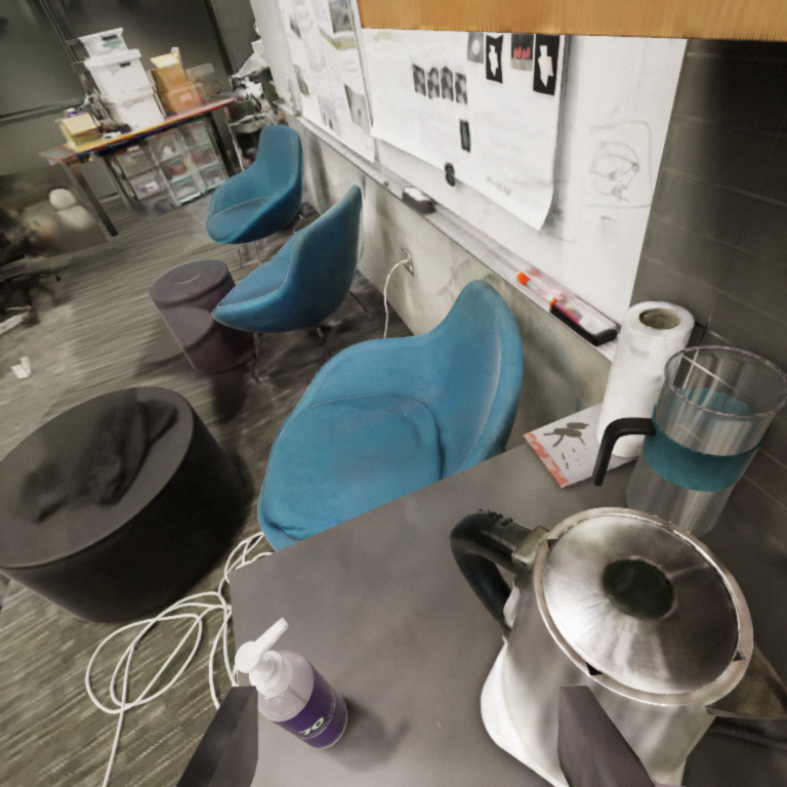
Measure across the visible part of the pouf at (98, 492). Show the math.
Real span ≈ 79.4 cm
Edges: (49, 420), (173, 600)
Span in pixels = √((173 - 49)² + (600 - 420)²) = 219 px
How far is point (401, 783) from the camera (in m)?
0.41
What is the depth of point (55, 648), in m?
1.46
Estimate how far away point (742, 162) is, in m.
0.39
